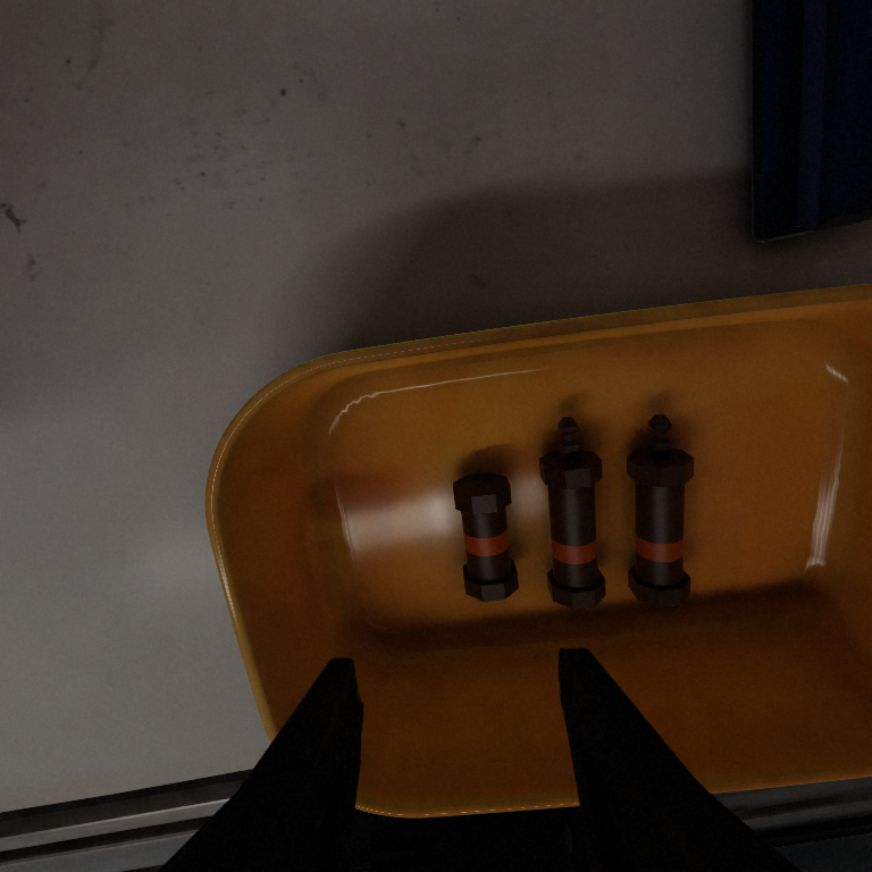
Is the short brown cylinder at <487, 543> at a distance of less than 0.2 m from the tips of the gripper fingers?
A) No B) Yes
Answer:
B
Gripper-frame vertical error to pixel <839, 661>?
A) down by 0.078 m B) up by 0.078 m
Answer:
A
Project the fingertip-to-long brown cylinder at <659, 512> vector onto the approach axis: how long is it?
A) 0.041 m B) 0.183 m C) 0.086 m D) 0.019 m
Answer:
C
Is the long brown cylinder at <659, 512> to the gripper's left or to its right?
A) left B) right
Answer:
B
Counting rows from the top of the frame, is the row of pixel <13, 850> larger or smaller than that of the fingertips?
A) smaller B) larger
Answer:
B
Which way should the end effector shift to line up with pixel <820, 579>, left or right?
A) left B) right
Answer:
B
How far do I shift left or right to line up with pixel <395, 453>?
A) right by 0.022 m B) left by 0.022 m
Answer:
B
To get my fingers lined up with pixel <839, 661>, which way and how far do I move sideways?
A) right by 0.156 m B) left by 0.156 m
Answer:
A
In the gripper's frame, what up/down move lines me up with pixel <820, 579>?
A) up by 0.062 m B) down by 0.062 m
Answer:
B
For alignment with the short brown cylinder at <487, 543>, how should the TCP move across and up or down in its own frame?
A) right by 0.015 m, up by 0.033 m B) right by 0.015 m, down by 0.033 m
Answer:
B
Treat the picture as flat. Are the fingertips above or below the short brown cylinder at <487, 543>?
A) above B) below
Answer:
B
